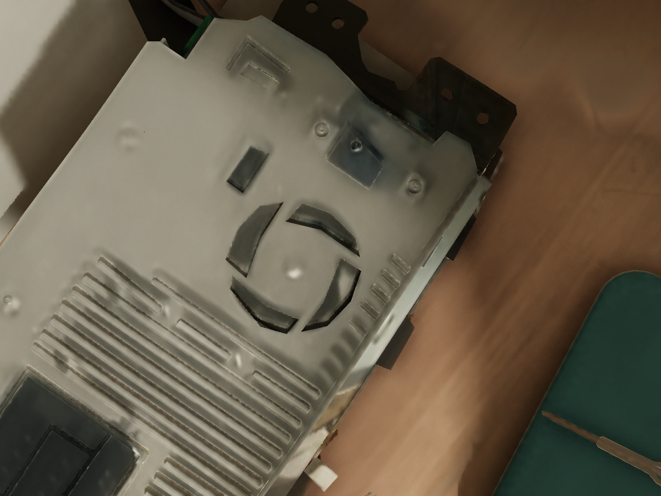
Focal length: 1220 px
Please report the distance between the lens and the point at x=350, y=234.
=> 0.368 metres
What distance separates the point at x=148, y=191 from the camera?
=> 0.367 metres
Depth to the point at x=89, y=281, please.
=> 0.362 metres
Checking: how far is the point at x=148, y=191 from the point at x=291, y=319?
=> 0.058 metres
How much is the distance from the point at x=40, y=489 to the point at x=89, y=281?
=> 0.063 metres
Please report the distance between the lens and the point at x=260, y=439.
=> 0.356 metres
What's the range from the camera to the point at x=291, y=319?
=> 0.364 metres
